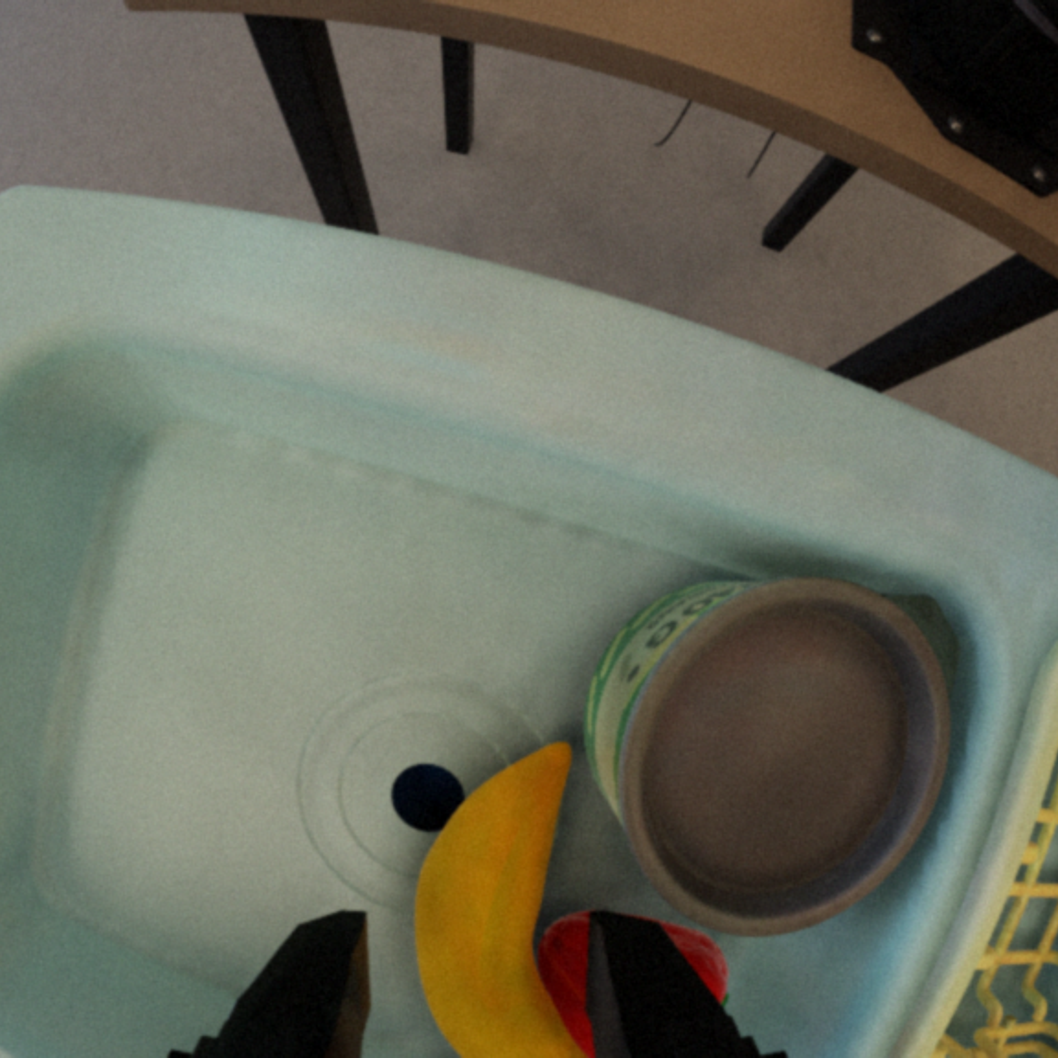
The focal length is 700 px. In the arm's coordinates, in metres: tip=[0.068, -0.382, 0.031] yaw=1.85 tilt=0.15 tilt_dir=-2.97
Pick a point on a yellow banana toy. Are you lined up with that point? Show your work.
Yellow banana toy: at (456, 908)
Spot straight below the gripper: (480, 937)
Offset right in the image ≈ -0.005 m
Offset up in the image ≈ 0.007 m
Image right, in the arm's axes = (cos(yaw), sin(yaw)) = (cos(1.85), sin(1.85)) = (-0.276, 0.961)
Image up, in the arm's axes = (-sin(yaw), cos(yaw)) = (-0.961, -0.276)
Move = offset right × image right + offset up × image up = -0.005 × (-0.276, 0.961) + 0.007 × (-0.961, -0.276) = (-0.005, -0.007) m
Target = tip + move = (0.068, -0.382) + (-0.005, -0.007) = (0.063, -0.389) m
Length of the move = √((-0.005)² + (-0.007)²) = 0.009 m
Lined up (within 0.02 m)? 0.009 < 0.02, so yes
